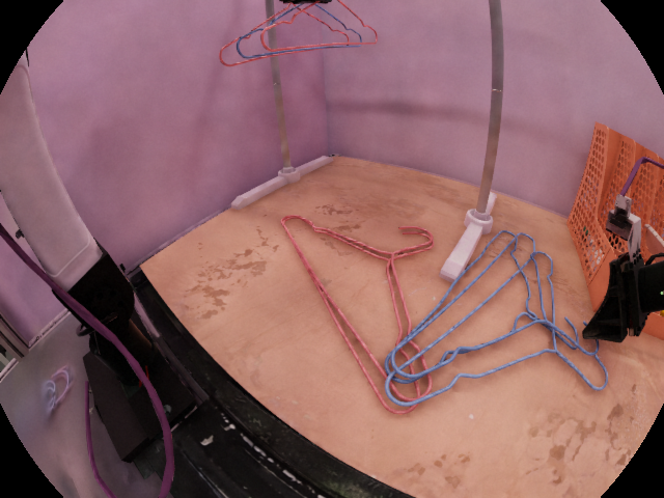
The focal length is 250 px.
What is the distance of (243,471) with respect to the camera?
15.4 centimetres

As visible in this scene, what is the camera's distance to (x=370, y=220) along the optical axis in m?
0.482

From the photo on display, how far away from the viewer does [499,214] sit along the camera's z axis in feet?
1.603

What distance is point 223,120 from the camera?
51.0 cm

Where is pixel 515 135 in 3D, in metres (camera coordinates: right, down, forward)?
(0.481, -0.298, 0.493)

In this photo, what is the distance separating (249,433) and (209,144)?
56.6 centimetres

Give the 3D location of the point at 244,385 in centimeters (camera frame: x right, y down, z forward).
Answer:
(-9.4, 14.6, 23.2)

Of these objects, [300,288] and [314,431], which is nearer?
[314,431]

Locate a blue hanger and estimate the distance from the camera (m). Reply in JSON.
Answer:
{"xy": [455, 353], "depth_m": 0.226}

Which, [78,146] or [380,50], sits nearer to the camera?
[78,146]

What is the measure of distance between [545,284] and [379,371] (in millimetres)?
318

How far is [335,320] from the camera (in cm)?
29.5

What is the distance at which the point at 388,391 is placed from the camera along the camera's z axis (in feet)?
0.673

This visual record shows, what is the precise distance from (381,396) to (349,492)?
3.95 inches

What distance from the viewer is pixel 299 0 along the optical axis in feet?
0.912

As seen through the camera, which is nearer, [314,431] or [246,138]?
[314,431]

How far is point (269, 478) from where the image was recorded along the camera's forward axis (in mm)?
151

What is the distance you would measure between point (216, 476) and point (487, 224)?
0.544 m
